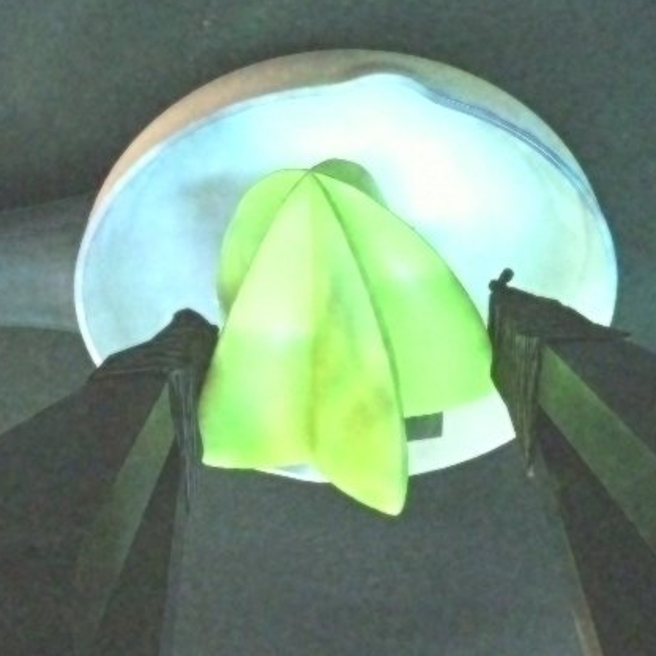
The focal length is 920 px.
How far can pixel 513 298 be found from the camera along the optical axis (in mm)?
138

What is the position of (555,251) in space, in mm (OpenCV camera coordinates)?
(54, -18, 215)

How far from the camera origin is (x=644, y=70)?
197 millimetres

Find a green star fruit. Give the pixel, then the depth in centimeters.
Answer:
(339, 289), 11.9 centimeters

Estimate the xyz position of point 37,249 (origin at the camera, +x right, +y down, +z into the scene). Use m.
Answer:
(-0.060, -0.016, 0.190)

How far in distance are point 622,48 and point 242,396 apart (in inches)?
4.66

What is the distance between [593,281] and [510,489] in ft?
0.405

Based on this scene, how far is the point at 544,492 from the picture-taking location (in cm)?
12.8

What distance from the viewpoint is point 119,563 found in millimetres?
91

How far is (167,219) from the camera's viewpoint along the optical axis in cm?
21.3

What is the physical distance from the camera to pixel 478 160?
207mm

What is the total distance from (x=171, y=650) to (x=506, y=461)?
194mm

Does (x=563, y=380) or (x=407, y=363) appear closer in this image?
(x=563, y=380)

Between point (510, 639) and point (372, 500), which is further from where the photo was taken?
point (510, 639)

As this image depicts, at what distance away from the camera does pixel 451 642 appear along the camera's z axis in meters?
0.386

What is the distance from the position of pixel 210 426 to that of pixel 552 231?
10.9cm

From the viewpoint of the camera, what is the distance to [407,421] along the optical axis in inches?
8.34

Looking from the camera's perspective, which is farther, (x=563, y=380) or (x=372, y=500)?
(x=372, y=500)
